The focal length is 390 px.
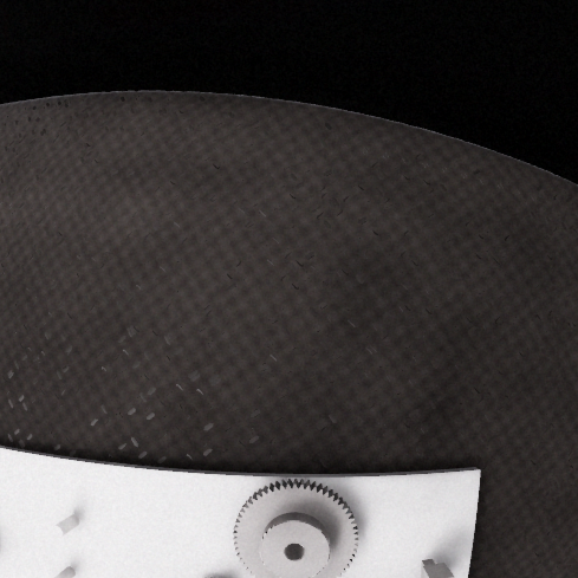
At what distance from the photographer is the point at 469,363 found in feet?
0.615

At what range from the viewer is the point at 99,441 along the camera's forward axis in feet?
0.626

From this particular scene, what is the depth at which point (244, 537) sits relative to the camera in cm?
16.1

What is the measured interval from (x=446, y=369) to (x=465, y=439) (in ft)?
0.130

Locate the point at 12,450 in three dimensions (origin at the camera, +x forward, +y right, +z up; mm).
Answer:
(185, -175, -92)

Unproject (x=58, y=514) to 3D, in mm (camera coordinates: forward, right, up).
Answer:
(176, -142, -128)

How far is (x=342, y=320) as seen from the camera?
19.5cm

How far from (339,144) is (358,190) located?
0.101 feet

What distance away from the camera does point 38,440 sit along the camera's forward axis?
19.3cm

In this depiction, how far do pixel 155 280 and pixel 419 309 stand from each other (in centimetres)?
14.1

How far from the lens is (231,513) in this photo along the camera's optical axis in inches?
6.82

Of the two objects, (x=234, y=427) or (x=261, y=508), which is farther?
(x=234, y=427)

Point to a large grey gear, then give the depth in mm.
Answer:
(292,515), 158 mm

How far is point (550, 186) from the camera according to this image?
20.2cm

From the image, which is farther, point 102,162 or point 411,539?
point 102,162

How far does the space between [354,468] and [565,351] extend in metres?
0.142

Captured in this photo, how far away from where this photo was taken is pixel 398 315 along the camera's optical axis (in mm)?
194
